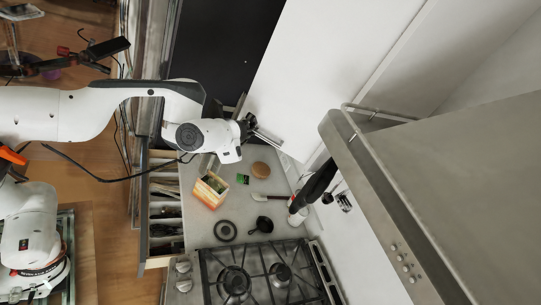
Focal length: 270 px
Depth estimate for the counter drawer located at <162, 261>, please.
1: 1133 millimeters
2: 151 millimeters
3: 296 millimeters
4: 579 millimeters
1
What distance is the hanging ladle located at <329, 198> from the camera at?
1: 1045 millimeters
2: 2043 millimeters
1
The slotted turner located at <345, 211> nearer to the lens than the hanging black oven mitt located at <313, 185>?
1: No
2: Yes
1
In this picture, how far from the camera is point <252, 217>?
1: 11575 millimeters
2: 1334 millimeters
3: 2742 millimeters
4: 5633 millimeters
2
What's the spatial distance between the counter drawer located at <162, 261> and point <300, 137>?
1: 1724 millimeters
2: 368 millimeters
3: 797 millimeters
3
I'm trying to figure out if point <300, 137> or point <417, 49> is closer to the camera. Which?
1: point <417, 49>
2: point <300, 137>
1
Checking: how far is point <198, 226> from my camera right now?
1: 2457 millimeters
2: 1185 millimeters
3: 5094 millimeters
2
